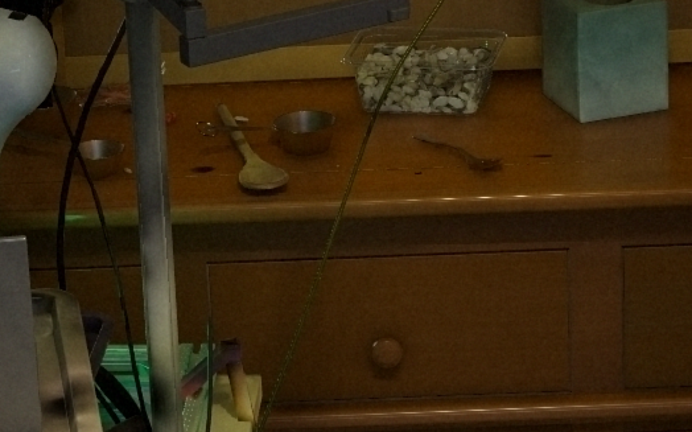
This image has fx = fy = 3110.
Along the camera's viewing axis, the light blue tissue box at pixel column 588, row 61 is 11.6 feet out.
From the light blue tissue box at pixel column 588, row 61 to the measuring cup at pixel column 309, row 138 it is 1.1 feet.
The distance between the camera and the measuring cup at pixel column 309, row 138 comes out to 11.4 feet.
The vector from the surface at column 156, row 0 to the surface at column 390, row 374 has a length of 3.0 feet.
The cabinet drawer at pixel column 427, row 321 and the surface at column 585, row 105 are 1.0 feet apart.
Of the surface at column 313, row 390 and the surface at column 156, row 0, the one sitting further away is the surface at column 313, row 390.
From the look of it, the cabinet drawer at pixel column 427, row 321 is 11.4 feet from the camera.
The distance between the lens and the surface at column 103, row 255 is 11.3 feet.
